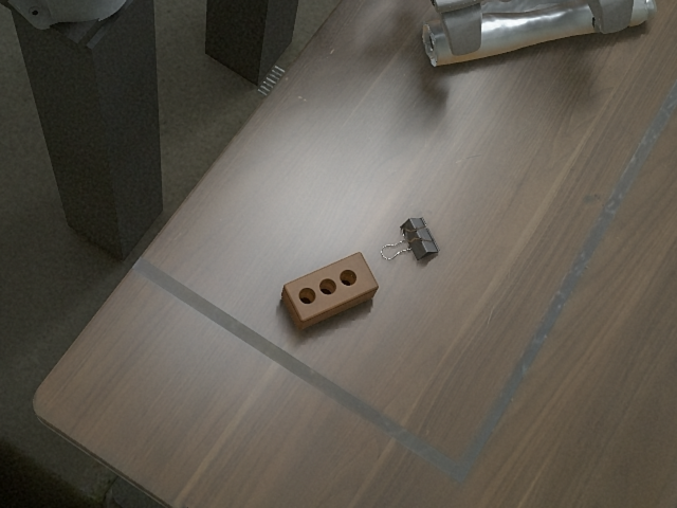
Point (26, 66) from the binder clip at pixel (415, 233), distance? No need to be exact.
0.7 m
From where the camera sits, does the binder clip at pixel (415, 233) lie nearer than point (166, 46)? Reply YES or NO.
YES
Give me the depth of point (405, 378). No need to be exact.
1.4 m
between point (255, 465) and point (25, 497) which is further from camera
point (25, 497)
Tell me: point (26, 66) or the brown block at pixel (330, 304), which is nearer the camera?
the brown block at pixel (330, 304)
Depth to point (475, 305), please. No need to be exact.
1.5 m
